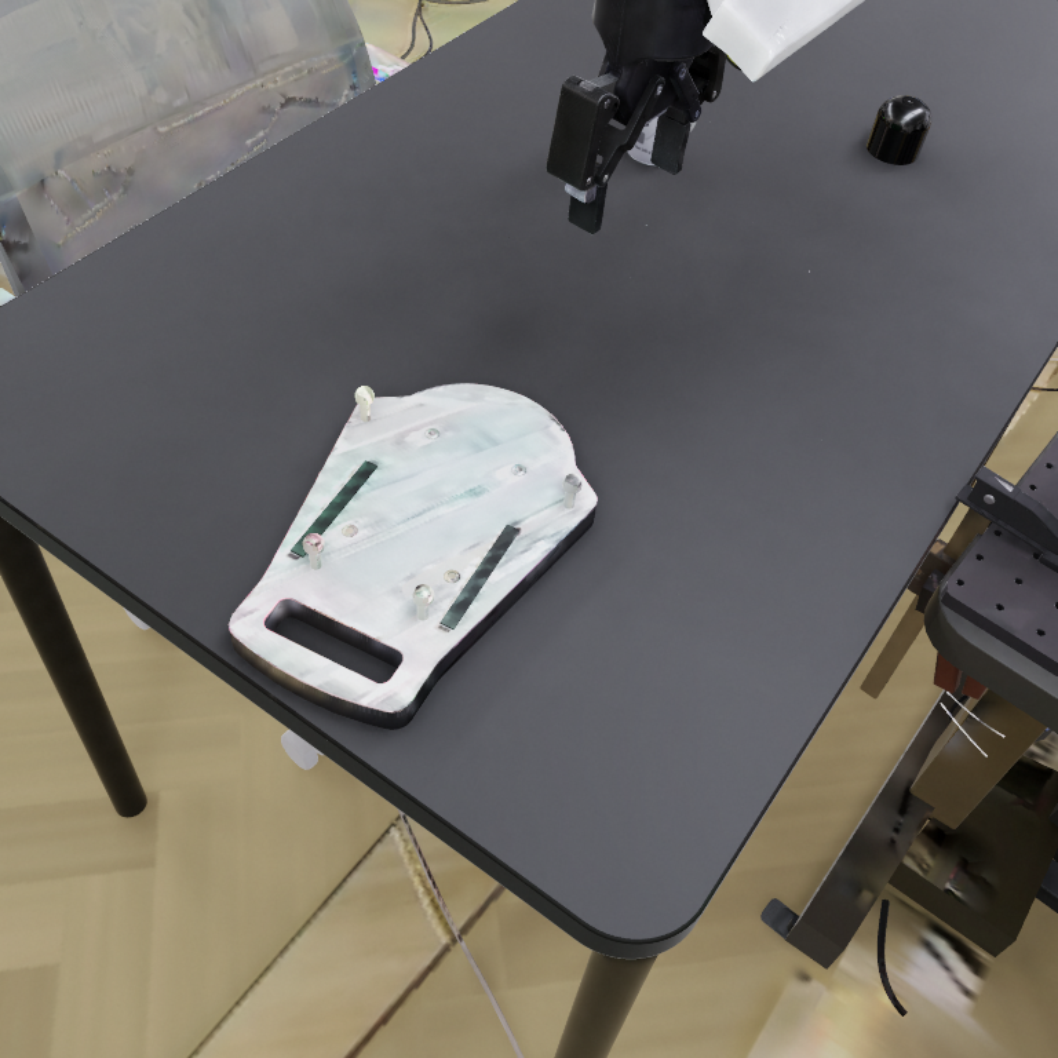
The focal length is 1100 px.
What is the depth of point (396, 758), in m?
0.65
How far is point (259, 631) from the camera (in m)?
0.67
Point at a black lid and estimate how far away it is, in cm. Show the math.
Location: (900, 116)
Endpoints: (875, 120), (925, 138)
Apparent span = √((925 - 875)² + (138 - 120)²) = 53 px
True span ≈ 5.2 cm
Depth = focal length × true span / apparent span = 1100 × 5.2 / 53 = 107.9 cm
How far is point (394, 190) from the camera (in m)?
1.00
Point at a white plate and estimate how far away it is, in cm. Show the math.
Location: (448, 536)
Endpoints: (309, 489), (515, 603)
Apparent span = √((515 - 309)² + (603 - 489)²) = 235 px
True span ≈ 16.0 cm
Depth = focal length × true span / apparent span = 1100 × 16.0 / 235 = 74.9 cm
